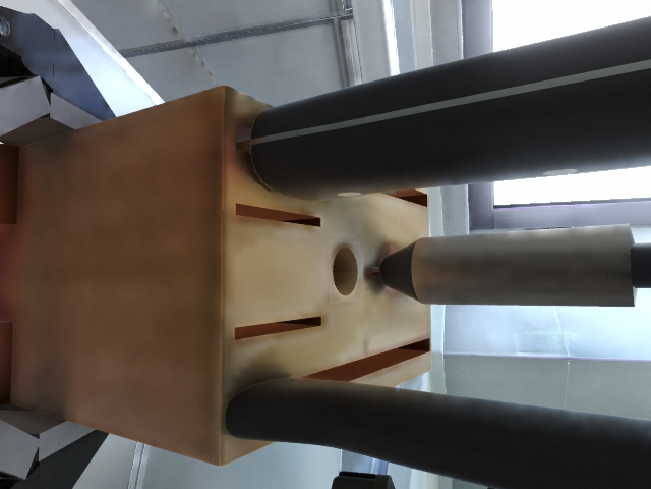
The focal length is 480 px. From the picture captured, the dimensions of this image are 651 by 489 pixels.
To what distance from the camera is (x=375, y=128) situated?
0.263 ft

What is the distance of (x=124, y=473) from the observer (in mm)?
363

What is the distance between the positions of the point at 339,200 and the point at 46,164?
0.252 ft

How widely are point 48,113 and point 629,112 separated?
115mm

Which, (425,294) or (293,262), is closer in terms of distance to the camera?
(293,262)

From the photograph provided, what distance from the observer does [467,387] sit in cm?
141.8

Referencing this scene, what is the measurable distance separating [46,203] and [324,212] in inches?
2.85

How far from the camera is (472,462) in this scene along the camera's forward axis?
0.218ft

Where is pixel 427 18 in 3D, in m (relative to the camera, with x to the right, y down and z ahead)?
(0.275, -0.605, 1.293)

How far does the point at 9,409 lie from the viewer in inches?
4.96

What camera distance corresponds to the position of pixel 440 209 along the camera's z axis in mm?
1574

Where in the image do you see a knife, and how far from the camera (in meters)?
(418, 429), 0.072 meters

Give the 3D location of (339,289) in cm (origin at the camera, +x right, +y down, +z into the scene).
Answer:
(0.4, 1.2, 13.0)

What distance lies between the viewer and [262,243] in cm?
9.8

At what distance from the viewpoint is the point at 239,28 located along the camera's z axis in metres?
0.922

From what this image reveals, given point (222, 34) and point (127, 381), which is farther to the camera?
point (222, 34)

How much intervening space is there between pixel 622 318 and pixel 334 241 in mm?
1516

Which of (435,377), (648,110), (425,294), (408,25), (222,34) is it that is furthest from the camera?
(435,377)
